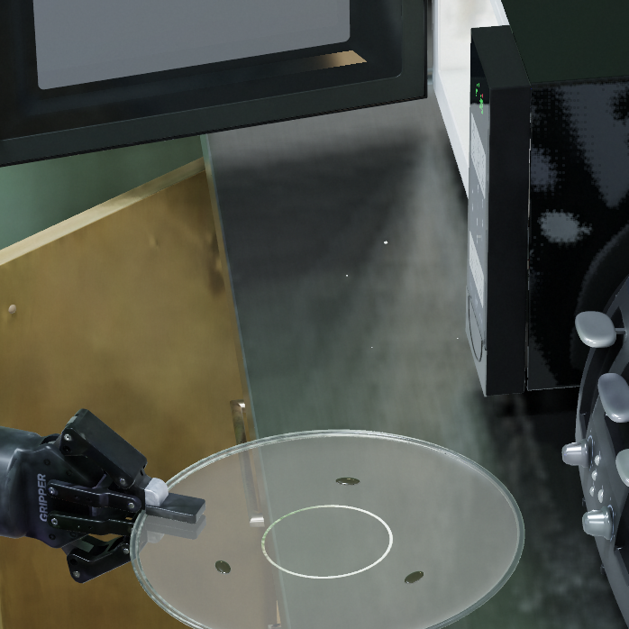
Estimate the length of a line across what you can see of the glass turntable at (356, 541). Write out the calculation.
Physical size: about 26.4 cm
Opposite edges: (129, 541), (524, 541)
Size in pixels = 524 - 129 = 395 px
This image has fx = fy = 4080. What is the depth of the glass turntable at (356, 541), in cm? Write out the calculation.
Depth = focal length * physical size / size in pixels = 4080 * 26.4 / 395 = 272.7 cm
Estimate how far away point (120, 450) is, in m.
2.768
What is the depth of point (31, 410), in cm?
339.3
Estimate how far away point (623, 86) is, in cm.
285.1
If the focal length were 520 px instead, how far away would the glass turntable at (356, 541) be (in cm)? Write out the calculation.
Depth = focal length * physical size / size in pixels = 520 * 26.4 / 395 = 34.8 cm
